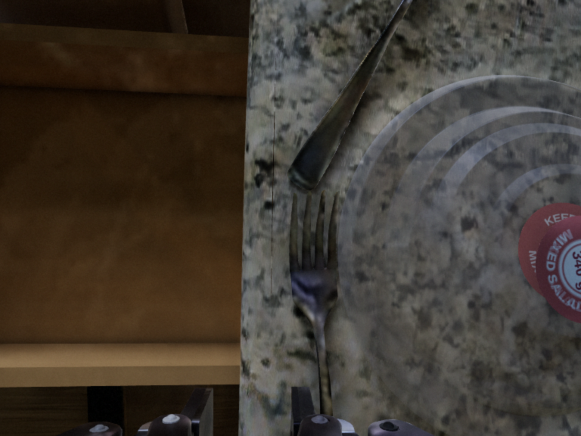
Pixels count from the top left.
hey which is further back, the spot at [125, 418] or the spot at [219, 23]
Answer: the spot at [125, 418]
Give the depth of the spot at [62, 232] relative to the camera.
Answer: 0.377 m
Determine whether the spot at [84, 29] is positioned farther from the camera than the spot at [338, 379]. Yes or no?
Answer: yes
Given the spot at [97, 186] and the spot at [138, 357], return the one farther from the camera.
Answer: the spot at [97, 186]
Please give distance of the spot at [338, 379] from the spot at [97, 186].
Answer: 0.280 m
